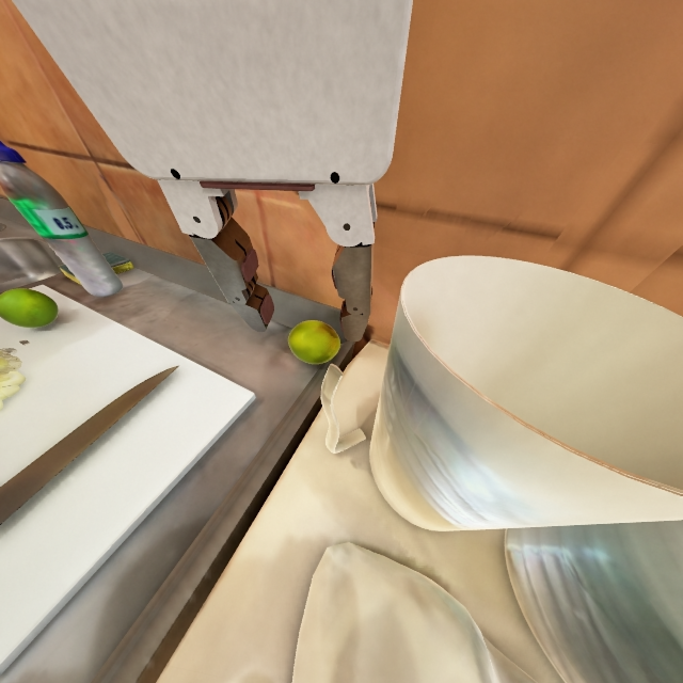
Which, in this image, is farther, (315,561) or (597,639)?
(315,561)

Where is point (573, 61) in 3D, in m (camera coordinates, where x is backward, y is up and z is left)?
(-0.128, 0.168, -0.139)

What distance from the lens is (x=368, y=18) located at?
0.075 metres

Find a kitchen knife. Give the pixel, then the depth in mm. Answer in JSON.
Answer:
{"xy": [30, 485], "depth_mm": 186}

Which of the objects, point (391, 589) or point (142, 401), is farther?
point (142, 401)

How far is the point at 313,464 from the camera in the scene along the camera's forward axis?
0.203 meters

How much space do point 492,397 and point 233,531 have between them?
0.244m

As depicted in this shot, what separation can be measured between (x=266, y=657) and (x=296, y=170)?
0.282 metres

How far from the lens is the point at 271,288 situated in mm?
363

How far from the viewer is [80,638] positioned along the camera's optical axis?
144mm

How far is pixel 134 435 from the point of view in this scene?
22.9cm

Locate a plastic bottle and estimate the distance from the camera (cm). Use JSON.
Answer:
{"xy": [72, 241], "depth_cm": 35.1}

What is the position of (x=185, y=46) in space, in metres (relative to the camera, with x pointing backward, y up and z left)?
(-0.086, 0.119, 0.063)

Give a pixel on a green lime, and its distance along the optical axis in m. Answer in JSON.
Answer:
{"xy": [25, 314], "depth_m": 0.307}

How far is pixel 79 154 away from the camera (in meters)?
0.374

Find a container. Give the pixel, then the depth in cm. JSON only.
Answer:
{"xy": [542, 374], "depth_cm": 14.9}

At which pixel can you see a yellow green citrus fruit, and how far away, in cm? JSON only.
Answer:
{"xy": [307, 334], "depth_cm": 27.5}

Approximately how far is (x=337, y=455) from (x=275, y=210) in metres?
0.298

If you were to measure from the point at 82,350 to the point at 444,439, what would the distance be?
0.470 m

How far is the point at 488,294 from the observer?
5.87 inches

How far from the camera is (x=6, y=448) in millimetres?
213

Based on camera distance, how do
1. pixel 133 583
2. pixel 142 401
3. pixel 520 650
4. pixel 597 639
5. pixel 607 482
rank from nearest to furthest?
pixel 607 482, pixel 597 639, pixel 520 650, pixel 133 583, pixel 142 401
